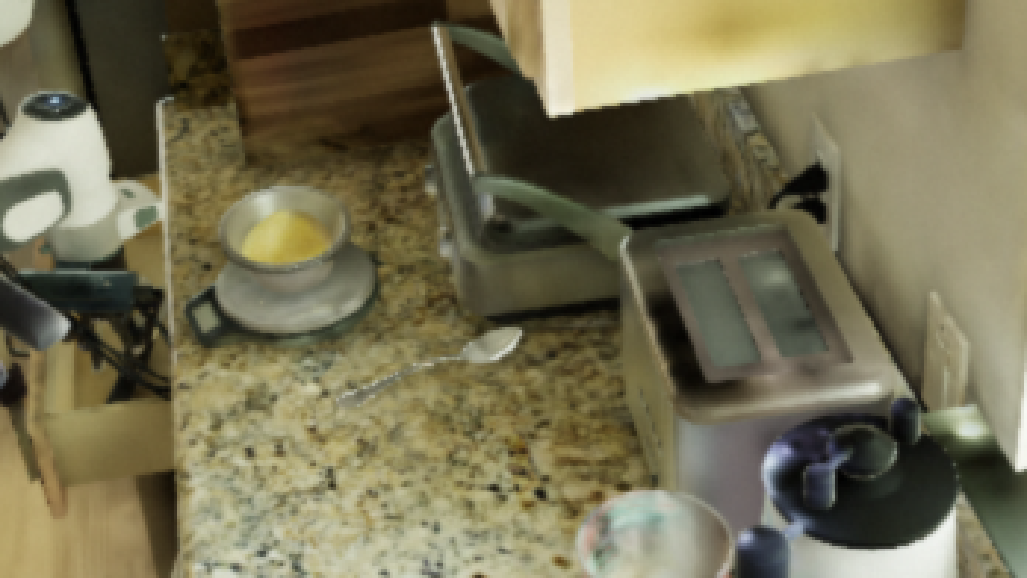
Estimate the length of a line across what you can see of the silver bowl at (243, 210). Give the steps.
Physical size ~ 13.5 cm
Edges: (221, 227), (350, 227)
Size in the image = 350 - 221 = 129 px
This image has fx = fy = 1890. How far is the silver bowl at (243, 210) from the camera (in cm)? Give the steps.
Distance from the camera = focal length * physical size / size in the image = 1890 * 13.5 / 129 = 197.8 cm
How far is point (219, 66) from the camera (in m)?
2.303
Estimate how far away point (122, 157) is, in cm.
241.8
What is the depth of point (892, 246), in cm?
159.4
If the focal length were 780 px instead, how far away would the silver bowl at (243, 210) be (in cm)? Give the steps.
Distance from the camera = focal length * physical size / size in the image = 780 * 13.5 / 129 = 81.6 cm
